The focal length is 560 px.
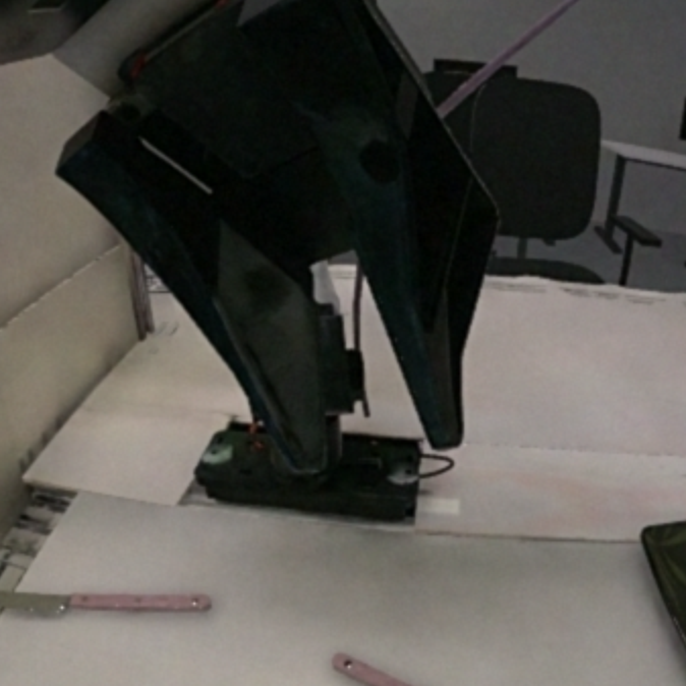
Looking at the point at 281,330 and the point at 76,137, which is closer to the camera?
the point at 76,137

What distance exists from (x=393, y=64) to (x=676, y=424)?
59.4 centimetres

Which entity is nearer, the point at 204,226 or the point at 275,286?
the point at 204,226

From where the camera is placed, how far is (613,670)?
30.4cm

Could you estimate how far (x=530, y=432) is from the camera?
552mm

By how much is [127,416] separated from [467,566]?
39.9cm

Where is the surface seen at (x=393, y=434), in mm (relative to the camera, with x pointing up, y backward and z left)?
(-93, -556, -51)

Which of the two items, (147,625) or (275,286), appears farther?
(147,625)

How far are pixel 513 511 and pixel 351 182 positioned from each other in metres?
0.41

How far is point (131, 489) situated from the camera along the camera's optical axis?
487 mm

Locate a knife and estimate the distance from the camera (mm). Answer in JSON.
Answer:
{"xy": [184, 603], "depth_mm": 370}

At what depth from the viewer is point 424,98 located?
128mm

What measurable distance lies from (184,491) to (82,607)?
149mm

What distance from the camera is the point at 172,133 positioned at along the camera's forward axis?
16.8 centimetres

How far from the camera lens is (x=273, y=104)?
0.14 metres

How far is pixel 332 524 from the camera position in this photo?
45.6cm

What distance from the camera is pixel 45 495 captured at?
496mm

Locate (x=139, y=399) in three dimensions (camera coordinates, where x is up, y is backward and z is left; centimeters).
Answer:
(-6.3, -61.8, 23.9)
